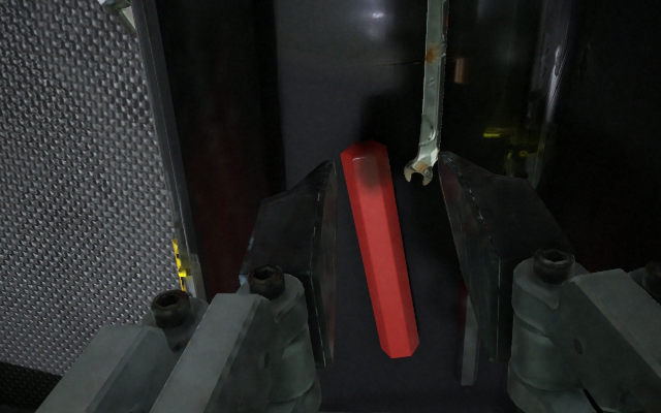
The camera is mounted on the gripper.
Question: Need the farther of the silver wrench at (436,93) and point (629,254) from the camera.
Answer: the silver wrench at (436,93)

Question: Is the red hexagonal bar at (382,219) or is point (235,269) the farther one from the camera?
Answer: the red hexagonal bar at (382,219)

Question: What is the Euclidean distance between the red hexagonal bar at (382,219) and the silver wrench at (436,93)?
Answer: 72 millimeters

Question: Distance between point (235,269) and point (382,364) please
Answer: 178 millimeters

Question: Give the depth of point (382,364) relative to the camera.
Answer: 376 millimeters

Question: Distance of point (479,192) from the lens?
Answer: 100 millimeters

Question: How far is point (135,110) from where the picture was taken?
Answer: 299 millimeters

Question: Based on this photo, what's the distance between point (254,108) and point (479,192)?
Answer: 184 millimeters

